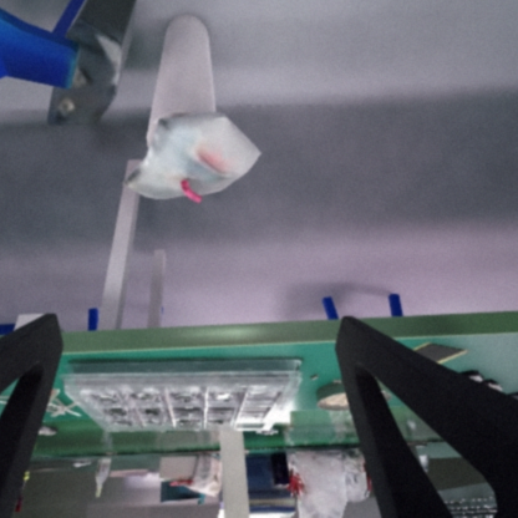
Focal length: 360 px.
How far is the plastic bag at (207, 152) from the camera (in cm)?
58.3
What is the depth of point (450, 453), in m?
1.206
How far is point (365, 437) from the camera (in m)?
0.098
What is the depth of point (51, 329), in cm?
10.7
